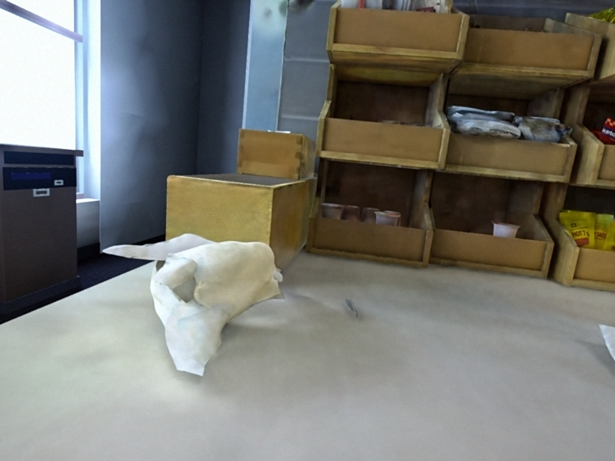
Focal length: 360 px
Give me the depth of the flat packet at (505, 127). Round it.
18 in.
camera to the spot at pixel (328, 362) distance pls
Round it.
9 in.
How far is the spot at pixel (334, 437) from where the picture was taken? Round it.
7 in.
